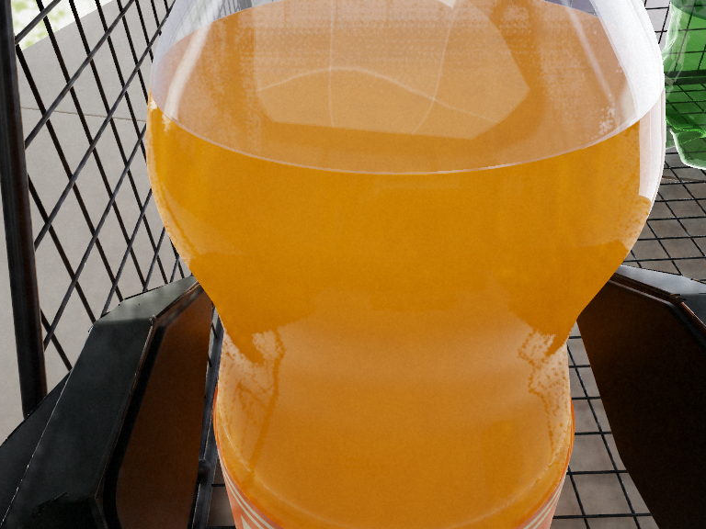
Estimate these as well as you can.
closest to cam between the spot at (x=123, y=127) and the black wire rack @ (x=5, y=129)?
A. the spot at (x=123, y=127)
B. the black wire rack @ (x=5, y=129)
B
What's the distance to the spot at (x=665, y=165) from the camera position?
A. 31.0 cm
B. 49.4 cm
A
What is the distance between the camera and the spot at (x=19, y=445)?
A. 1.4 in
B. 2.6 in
B
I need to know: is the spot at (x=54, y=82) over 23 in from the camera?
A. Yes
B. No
B
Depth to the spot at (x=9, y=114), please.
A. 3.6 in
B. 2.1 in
A
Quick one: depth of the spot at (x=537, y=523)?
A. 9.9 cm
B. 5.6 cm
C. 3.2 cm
A
